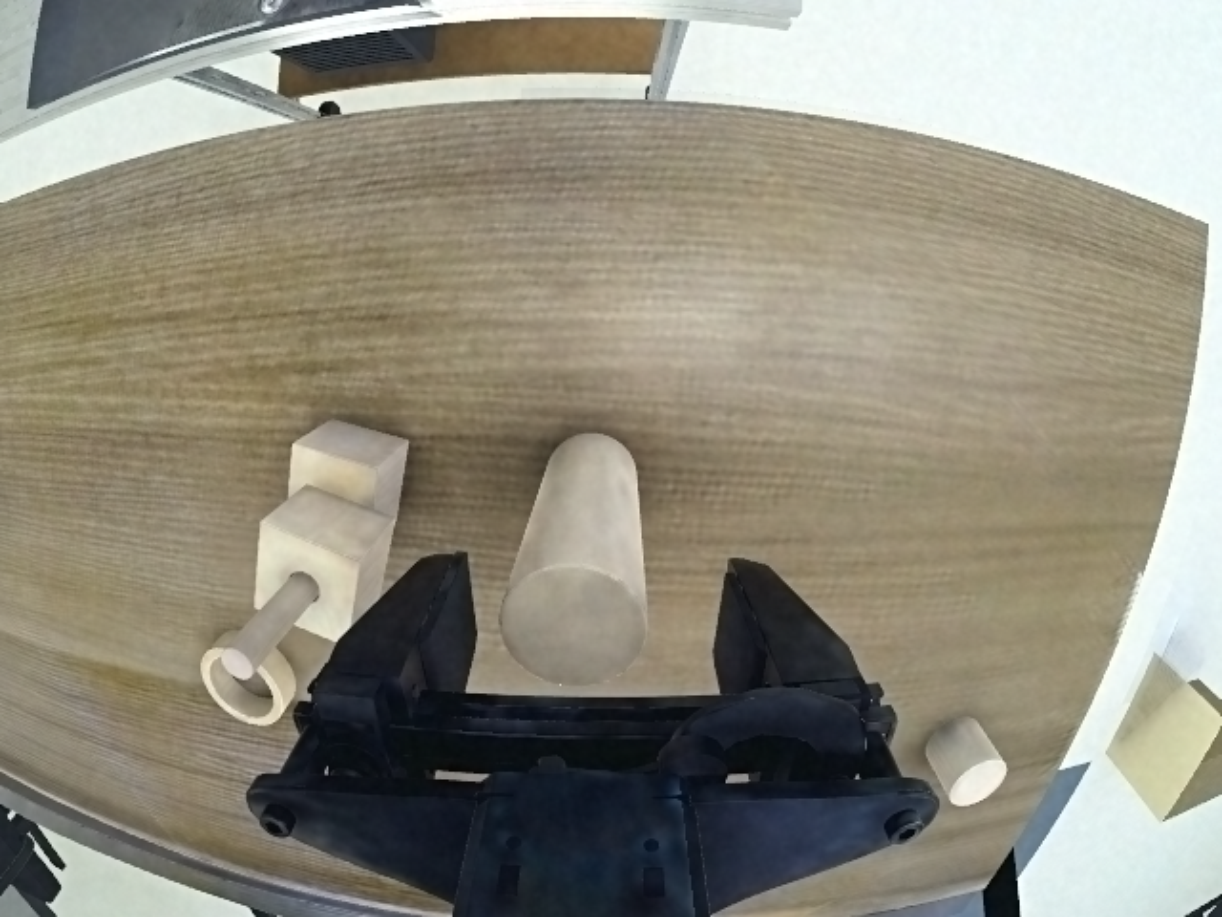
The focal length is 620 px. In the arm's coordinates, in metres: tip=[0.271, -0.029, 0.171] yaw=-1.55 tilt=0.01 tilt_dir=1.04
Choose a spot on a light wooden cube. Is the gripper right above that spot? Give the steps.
Light wooden cube: at (379, 472)
Going straight down, the gripper lands at: (602, 486)
Offset right in the picture ≈ -0.064 m
Offset up in the picture ≈ 0.014 m
Picture right, in the arm's axes = (cos(yaw), sin(yaw)) = (cos(-1.55), sin(-1.55)) = (0.021, -1.000)
Picture up, in the arm's axes = (-sin(yaw), cos(yaw)) = (1.000, 0.021)
Move = offset right · picture right + offset up · picture up = -0.064 · (0.021, -1.000) + 0.014 · (1.000, 0.021) = (0.013, 0.064) m
Goal = tip + move = (0.271, -0.029) + (0.013, 0.064) = (0.284, 0.035) m
Distance to move = √(0.013² + 0.064²) = 0.065 m
Lined up (within 0.02 m)? 0.065 ≥ 0.02, so no
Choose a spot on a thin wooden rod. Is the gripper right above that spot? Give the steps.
Thin wooden rod: at (294, 595)
Going straight down, the gripper lands at: (602, 486)
Offset right in the picture ≈ -0.077 m
Offset up in the picture ≈ -0.005 m
Picture right, in the arm's axes = (cos(yaw), sin(yaw)) = (cos(-1.55), sin(-1.55)) = (0.021, -1.000)
Picture up, in the arm's axes = (-sin(yaw), cos(yaw)) = (1.000, 0.021)
Move = offset right · picture right + offset up · picture up = -0.077 · (0.021, -1.000) + (-0.005) · (1.000, 0.021) = (-0.007, 0.077) m
Goal = tip + move = (0.271, -0.029) + (-0.007, 0.077) = (0.264, 0.048) m
Distance to move = √((-0.007)² + 0.077²) = 0.077 m
Lined up (within 0.02 m)? 0.077 ≥ 0.02, so no
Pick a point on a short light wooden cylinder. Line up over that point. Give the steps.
Short light wooden cylinder: at (951, 746)
Going straight down, the gripper lands at: (602, 486)
Offset right in the picture ≈ 0.154 m
Offset up in the picture ≈ -0.120 m
Picture right, in the arm's axes = (cos(yaw), sin(yaw)) = (cos(-1.55), sin(-1.55)) = (0.021, -1.000)
Picture up, in the arm's axes = (-sin(yaw), cos(yaw)) = (1.000, 0.021)
Move = offset right · picture right + offset up · picture up = 0.154 · (0.021, -1.000) + (-0.120) · (1.000, 0.021) = (-0.117, -0.157) m
Goal = tip + move = (0.271, -0.029) + (-0.117, -0.157) = (0.154, -0.186) m
Distance to move = √((-0.117)² + (-0.157)²) = 0.196 m
Lined up to begin with (within 0.02 m)? 0.196 ≥ 0.02, so no
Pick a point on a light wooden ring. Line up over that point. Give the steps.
Light wooden ring: at (252, 707)
Going straight down, the gripper lands at: (602, 486)
Offset right in the picture ≈ -0.155 m
Offset up in the picture ≈ -0.104 m
Picture right, in the arm's axes = (cos(yaw), sin(yaw)) = (cos(-1.55), sin(-1.55)) = (0.021, -1.000)
Picture up, in the arm's axes = (-sin(yaw), cos(yaw)) = (1.000, 0.021)
Move = offset right · picture right + offset up · picture up = -0.155 · (0.021, -1.000) + (-0.104) · (1.000, 0.021) = (-0.107, 0.153) m
Goal = tip + move = (0.271, -0.029) + (-0.107, 0.153) = (0.164, 0.124) m
Distance to move = √((-0.107)² + 0.153²) = 0.187 m
Lined up to begin with (within 0.02 m)? 0.187 ≥ 0.02, so no
